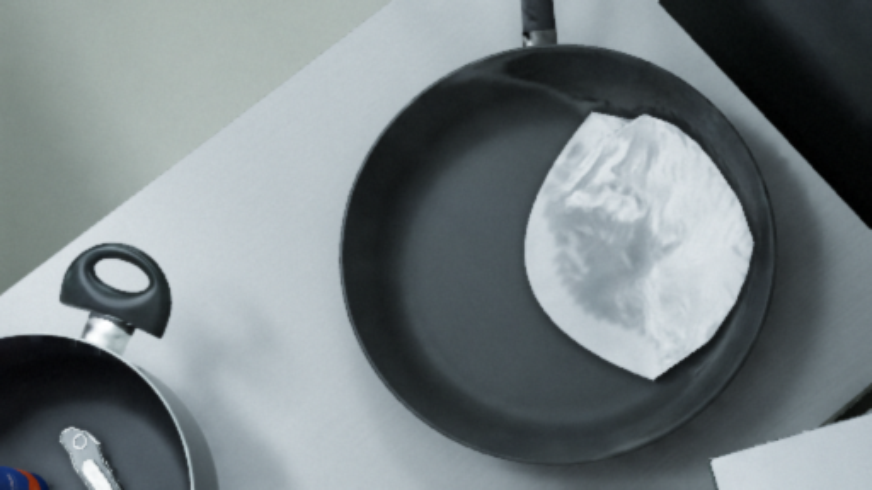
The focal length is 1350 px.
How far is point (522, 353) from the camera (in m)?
0.99
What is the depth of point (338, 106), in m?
1.06
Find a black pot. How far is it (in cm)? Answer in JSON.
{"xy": [94, 366], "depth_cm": 101.4}
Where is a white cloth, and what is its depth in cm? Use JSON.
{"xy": [658, 211], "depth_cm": 98.7}
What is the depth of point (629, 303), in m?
0.98
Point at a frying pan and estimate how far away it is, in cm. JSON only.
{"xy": [481, 308], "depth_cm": 100.3}
